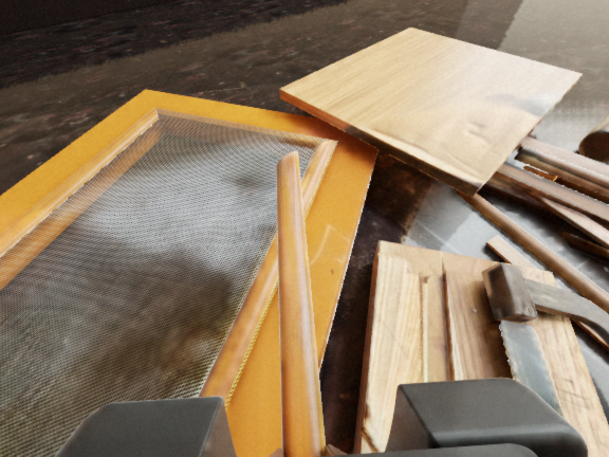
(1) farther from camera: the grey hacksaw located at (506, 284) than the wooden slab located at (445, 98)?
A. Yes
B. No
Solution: B
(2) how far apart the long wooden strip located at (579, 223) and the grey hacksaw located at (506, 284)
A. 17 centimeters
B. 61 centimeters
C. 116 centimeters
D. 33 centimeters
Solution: A
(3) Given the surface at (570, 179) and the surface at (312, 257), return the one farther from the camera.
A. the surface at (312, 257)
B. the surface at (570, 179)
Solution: B
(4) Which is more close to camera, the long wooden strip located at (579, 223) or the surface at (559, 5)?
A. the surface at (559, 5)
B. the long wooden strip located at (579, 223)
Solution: B
